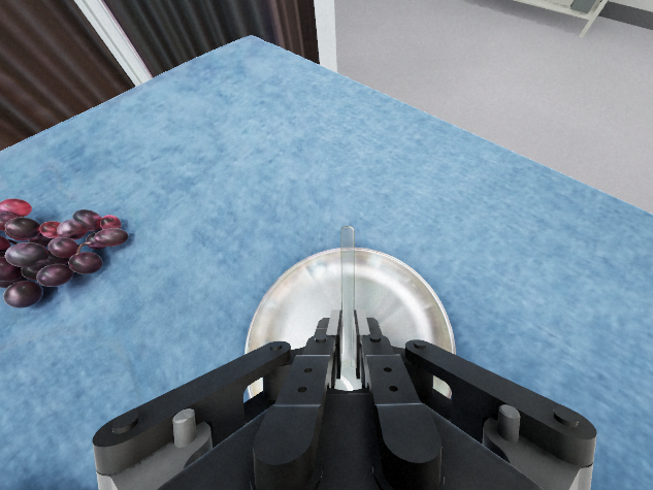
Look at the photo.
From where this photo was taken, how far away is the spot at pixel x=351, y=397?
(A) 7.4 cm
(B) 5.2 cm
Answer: A
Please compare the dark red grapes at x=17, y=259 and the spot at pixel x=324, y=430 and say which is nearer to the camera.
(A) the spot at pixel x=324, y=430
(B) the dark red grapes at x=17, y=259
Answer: A
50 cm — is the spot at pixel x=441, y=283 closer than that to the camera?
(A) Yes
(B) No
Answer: A
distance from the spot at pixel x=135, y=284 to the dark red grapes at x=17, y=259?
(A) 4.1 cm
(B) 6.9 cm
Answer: B
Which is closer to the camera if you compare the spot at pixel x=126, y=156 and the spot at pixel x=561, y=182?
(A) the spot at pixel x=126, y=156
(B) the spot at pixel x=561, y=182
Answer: B
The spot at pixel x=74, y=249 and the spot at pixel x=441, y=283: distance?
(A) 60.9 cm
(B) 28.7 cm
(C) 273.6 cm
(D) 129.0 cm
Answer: B
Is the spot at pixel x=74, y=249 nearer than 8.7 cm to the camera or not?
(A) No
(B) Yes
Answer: A
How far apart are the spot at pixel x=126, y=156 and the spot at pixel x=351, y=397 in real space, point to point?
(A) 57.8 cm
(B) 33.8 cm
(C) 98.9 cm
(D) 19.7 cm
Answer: B
